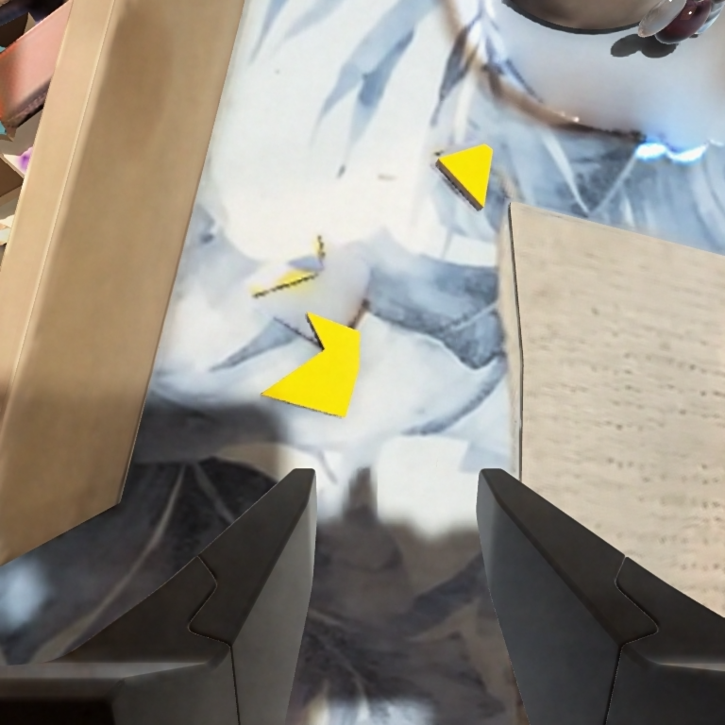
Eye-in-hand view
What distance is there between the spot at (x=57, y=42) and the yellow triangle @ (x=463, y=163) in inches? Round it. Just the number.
5
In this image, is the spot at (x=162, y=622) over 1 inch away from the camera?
Yes.
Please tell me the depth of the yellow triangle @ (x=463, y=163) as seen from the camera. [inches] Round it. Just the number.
8
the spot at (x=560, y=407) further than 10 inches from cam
No.
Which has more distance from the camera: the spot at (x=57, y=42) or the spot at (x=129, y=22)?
spot at (x=57, y=42)
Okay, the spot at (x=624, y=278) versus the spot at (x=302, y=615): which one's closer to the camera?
spot at (x=302, y=615)
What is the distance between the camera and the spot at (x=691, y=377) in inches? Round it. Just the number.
8
